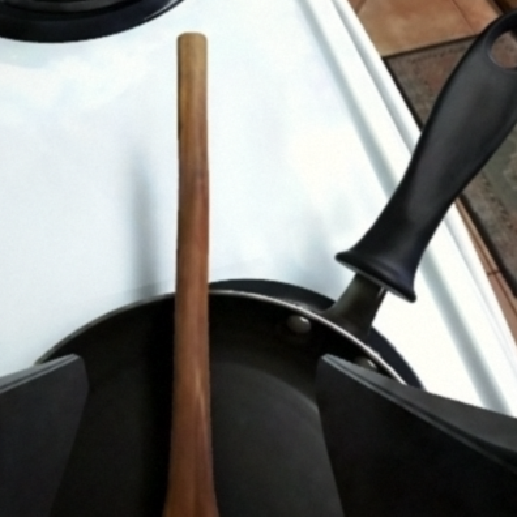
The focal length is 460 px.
### How far is point <269, 184> from the end of the gripper fingers?
A) 7 in
B) 49 in
C) 26 in
D) 13 in
A

### Could you estimate how far the wooden spoon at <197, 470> is from the camera?
A) 7 in
B) 3 in
A

### From the camera, how far is point <186, 265>?
A) 8 in
B) 12 in
C) 20 in
D) 34 in
A

